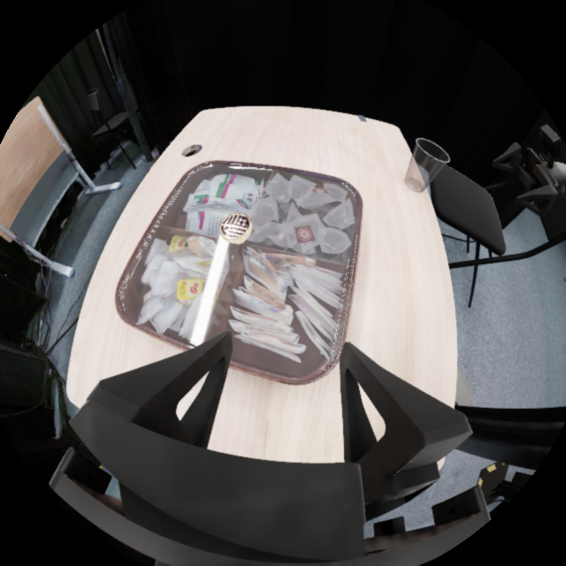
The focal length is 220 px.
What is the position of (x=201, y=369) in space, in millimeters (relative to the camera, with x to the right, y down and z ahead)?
(-31, 32, 73)

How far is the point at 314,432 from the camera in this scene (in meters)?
0.20

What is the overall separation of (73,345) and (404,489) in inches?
17.14

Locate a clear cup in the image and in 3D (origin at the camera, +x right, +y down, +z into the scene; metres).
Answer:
(422, 158), at (0.238, -0.212, 0.274)

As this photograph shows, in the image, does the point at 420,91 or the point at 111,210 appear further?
the point at 111,210

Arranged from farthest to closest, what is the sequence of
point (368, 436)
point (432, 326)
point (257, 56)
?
point (257, 56)
point (432, 326)
point (368, 436)

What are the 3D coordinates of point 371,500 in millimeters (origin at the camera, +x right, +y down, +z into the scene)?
(30, 74, 42)

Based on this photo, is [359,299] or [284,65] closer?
[359,299]

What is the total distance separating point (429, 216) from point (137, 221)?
0.53 m

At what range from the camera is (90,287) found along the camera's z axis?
271mm

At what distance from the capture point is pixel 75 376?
0.21 m

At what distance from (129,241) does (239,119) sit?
41.1cm

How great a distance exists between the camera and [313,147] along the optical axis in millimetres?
388

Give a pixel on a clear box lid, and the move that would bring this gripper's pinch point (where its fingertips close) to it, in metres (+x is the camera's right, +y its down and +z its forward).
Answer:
(284, 271), offset (-0.001, -0.046, 0.100)

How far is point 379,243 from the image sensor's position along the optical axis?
29.7cm

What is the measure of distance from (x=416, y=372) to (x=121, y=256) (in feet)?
1.56

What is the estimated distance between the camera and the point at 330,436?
0.662 ft

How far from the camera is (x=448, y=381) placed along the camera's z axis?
0.22 meters

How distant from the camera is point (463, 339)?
0.82 metres
